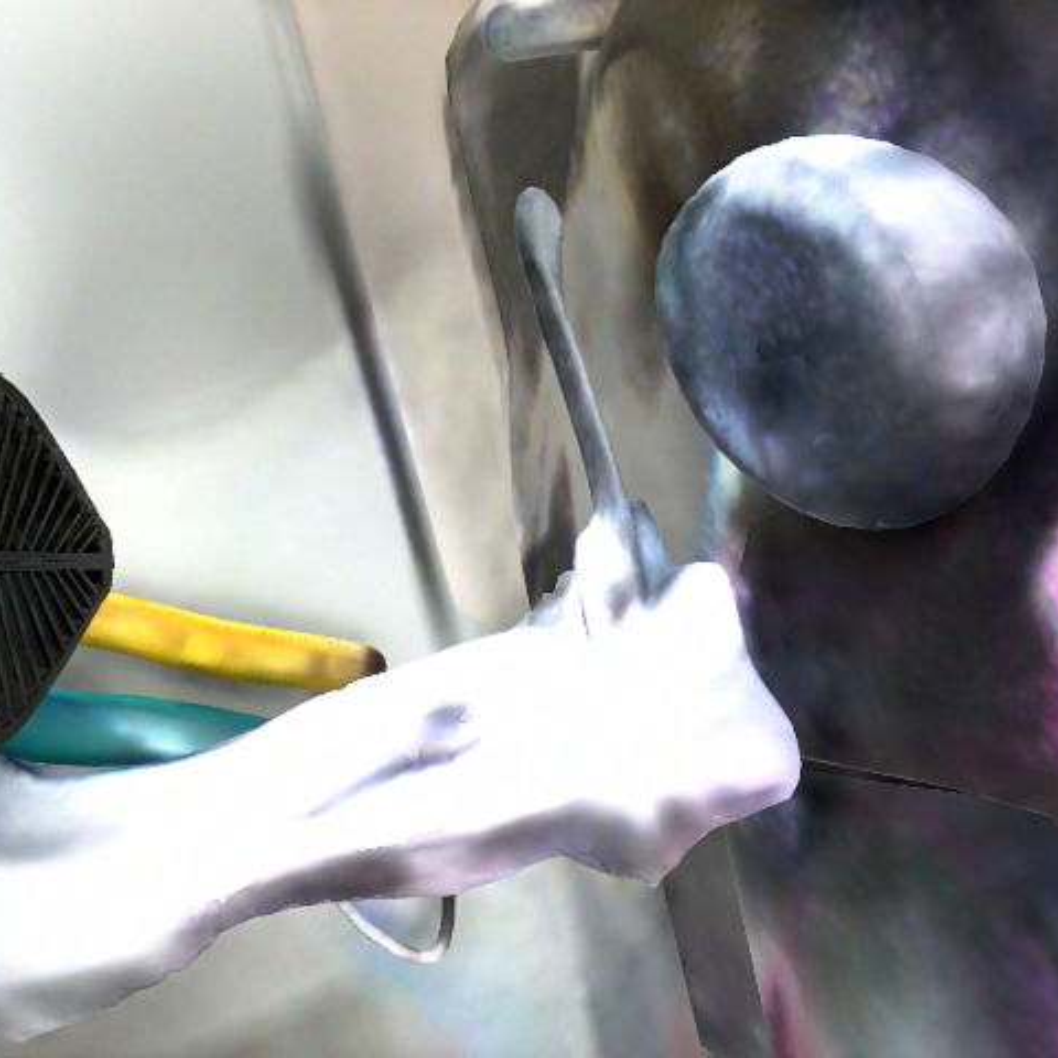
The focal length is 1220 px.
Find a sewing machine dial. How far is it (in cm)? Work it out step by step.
Location: (774, 320)
Endpoints: (709, 180), (998, 469)
Apparent size = sqrt((998 - 709)^2 + (469 - 180)^2) = 409 px
True size ≈ 5.3 cm
Distance = focal length * true size / apparent size = 1220 * 5.3 / 409 = 15.8 cm
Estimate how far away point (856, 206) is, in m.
0.14
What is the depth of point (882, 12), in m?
0.15
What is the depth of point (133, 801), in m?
0.22
